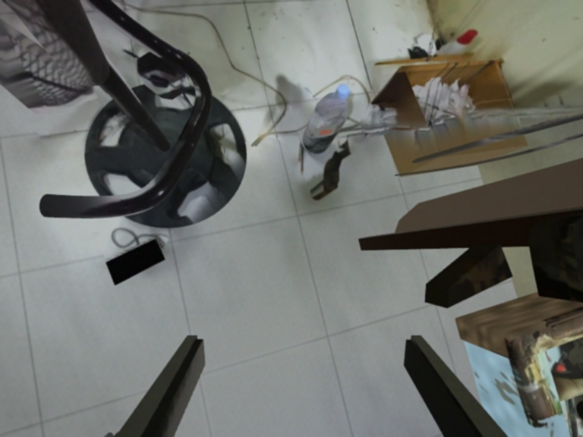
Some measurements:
The vertical component of the spot at pixel (89, 37)'s offset from the gripper axis, in the wrist image, is 228 mm up.
The left/right displacement of the spot at pixel (577, 329) relative to the tool tip is 245 mm right.
Only counting the approach direction, the spot at pixel (577, 329) is forward of the fingertip plane by 110 mm.
In the photo, the spot at pixel (89, 37) is found to the left of the gripper.
The depth of the spot at pixel (487, 344) is 243 mm.
Taken left-right from the claw, the spot at pixel (487, 344) is located 178 mm right.
Along the gripper's pointing direction, the spot at pixel (89, 37) lies ahead of the fingertips by 256 mm.
